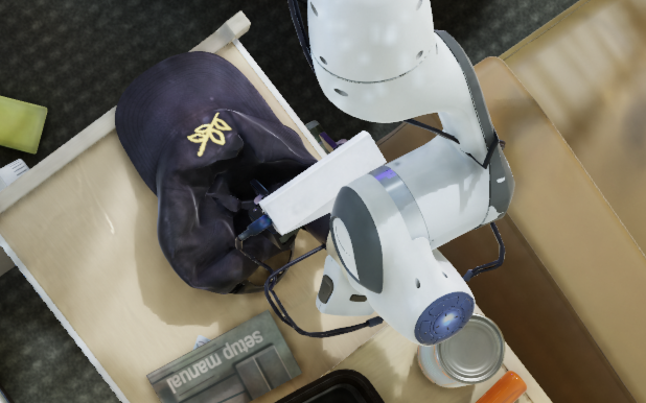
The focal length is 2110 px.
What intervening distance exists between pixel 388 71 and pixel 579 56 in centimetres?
89.3

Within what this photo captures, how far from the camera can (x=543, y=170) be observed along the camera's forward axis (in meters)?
2.388

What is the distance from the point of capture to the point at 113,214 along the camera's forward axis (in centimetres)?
232.3

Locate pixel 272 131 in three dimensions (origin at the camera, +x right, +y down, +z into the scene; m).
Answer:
(-0.056, -0.078, 2.321)

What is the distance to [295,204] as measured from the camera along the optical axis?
6.989 feet

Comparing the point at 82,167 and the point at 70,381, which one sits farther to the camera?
the point at 70,381

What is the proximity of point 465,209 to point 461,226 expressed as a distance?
0.065 feet

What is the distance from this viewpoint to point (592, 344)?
2.388 meters

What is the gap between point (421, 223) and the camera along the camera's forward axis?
6.633 ft

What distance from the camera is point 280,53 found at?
3.080 m

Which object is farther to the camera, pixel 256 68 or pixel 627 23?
pixel 627 23

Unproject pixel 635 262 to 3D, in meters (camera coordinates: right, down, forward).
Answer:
(0.355, 0.070, 2.393)

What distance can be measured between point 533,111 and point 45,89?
904mm

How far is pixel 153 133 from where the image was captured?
230.2cm

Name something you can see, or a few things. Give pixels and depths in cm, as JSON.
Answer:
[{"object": "yellow-green block", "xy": [17, 127], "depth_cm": 299.6}, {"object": "dark flat rectangle", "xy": [264, 353], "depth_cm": 232.2}, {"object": "orange cylinder", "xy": [487, 402], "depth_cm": 228.7}]

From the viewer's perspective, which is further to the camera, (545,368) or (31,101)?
(31,101)

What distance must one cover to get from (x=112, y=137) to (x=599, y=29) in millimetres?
692

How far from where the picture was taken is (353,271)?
6.781ft
